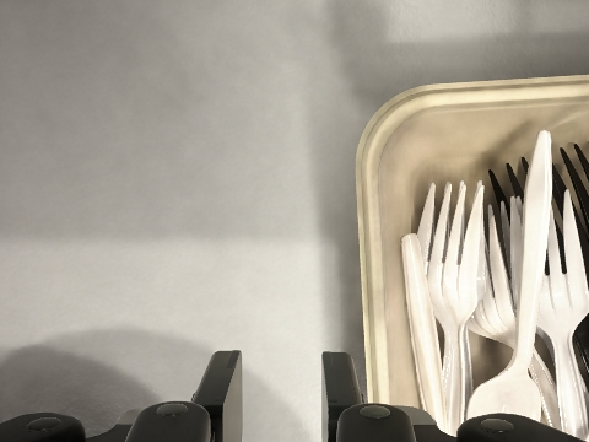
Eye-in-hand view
depth at the white plastic fork at (496, 314)	10.1 in
d(the white plastic fork at (496, 314), the white plastic spoon at (487, 397))	1.5 in
the white plastic spoon at (487, 397) observed depth	10.7 in
the point at (403, 359) distance from lens	9.9 in
lens-to-point at (535, 160) distance	9.2 in
